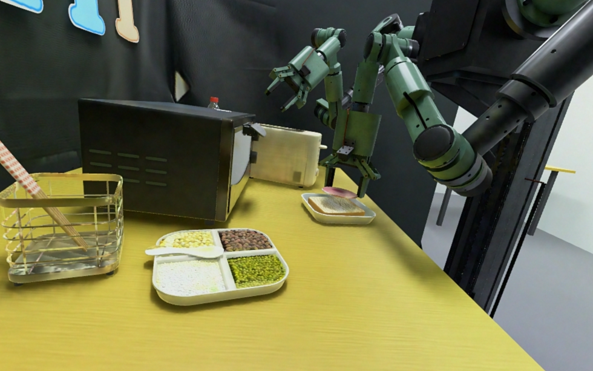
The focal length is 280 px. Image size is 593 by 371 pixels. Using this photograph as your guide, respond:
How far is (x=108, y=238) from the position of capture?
39.4cm

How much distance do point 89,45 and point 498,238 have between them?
1298 mm

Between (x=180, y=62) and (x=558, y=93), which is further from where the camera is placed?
(x=180, y=62)

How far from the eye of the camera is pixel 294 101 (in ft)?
2.494

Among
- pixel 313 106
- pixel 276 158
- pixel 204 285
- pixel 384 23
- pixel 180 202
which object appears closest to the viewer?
pixel 204 285

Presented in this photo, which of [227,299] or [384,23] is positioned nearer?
[227,299]

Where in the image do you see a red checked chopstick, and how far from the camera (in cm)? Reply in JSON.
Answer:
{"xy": [26, 188], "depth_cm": 32.4}

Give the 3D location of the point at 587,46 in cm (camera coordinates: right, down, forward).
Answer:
(35.8, -17.1, 34.6)

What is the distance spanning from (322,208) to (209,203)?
26.0 cm

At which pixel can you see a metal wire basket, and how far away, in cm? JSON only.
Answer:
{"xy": [108, 250], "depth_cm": 37.9}

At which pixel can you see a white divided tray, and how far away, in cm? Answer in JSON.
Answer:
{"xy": [193, 298], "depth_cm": 30.5}

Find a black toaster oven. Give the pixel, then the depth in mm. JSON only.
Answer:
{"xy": [191, 154], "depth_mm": 459}

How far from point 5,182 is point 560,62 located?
0.976 meters

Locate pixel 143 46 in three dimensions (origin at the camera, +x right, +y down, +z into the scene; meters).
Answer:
(-0.647, -0.589, 1.192)

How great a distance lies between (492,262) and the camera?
850 millimetres

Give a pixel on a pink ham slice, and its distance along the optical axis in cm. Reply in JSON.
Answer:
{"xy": [350, 195], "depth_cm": 64.8}

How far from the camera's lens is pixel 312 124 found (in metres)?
1.365

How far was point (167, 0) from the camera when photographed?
131.6cm

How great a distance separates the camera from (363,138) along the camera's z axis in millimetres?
625

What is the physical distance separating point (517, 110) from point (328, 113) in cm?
76.2

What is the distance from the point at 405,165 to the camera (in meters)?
1.489

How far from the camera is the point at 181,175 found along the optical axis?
46.8 centimetres
